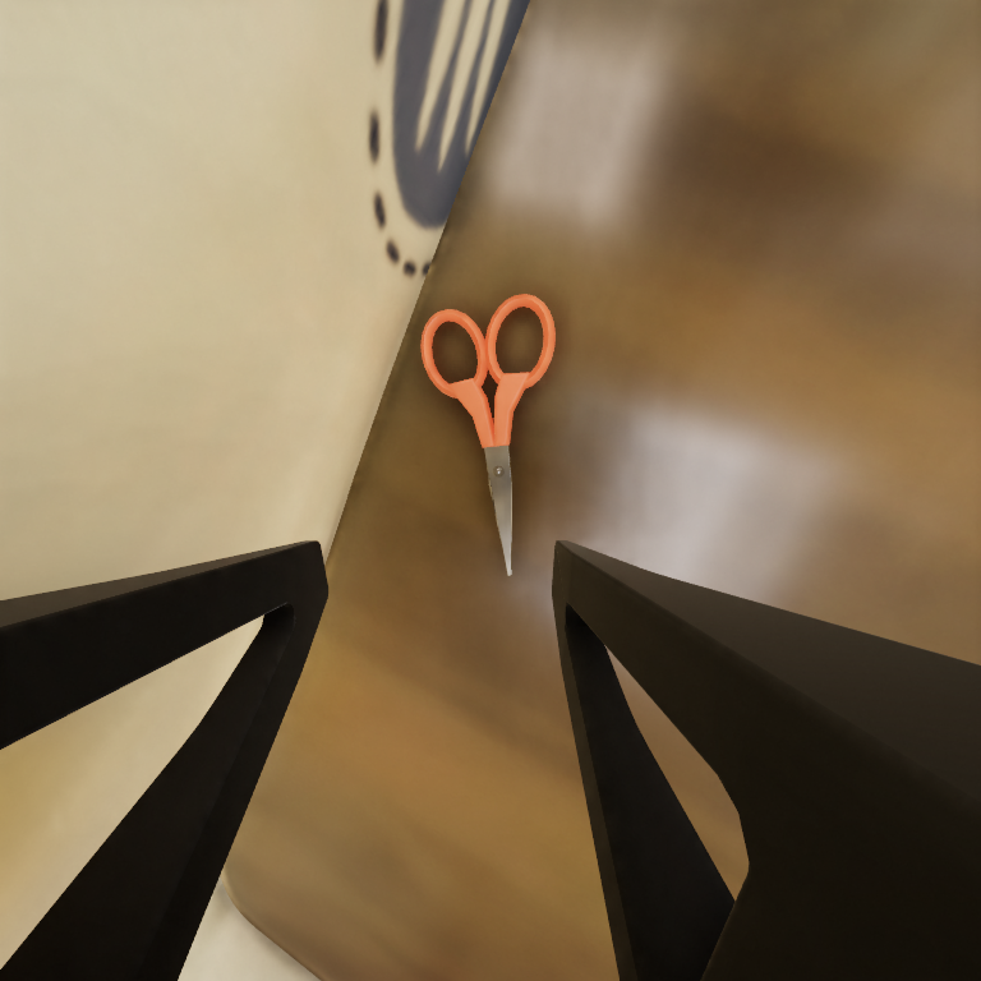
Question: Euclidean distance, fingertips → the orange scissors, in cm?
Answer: 6.8 centimeters

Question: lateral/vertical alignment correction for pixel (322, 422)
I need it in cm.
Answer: Left: 4.0 centimeters and up: 2.3 centimeters

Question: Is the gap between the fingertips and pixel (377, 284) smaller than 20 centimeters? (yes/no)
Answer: Yes

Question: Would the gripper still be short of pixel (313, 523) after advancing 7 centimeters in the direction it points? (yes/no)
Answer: No

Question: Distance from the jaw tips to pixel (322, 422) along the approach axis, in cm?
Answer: 4.5 centimeters

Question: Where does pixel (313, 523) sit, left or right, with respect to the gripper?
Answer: Left

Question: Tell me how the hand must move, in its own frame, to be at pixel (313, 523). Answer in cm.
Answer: Left: 5.2 centimeters, down: 1.4 centimeters and forward: 5.0 centimeters

